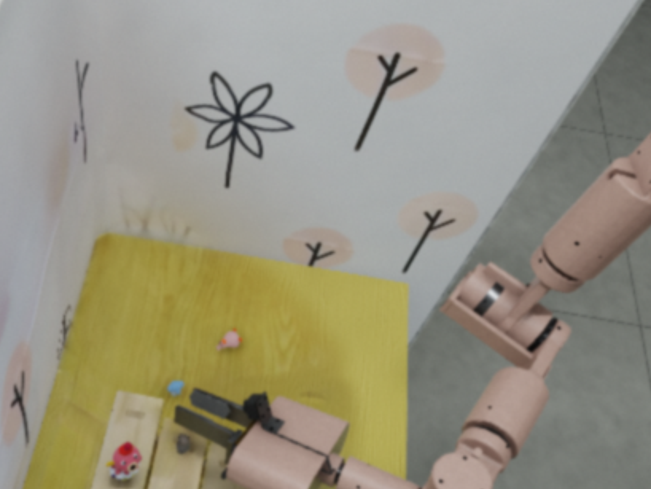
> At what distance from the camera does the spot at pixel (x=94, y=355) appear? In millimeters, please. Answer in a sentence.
From the lens, the spot at pixel (x=94, y=355) is about 1071 millimetres away.
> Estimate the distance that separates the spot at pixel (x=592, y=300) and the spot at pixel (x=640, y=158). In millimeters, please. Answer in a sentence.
The spot at pixel (x=592, y=300) and the spot at pixel (x=640, y=158) are 1611 millimetres apart.
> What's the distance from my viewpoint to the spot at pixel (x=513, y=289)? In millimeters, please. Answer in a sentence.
By my estimate, the spot at pixel (x=513, y=289) is 940 millimetres from the camera.
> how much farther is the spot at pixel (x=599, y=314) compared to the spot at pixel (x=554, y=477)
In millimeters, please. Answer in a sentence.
The depth gap between the spot at pixel (x=554, y=477) and the farther spot at pixel (x=599, y=314) is 354 millimetres.
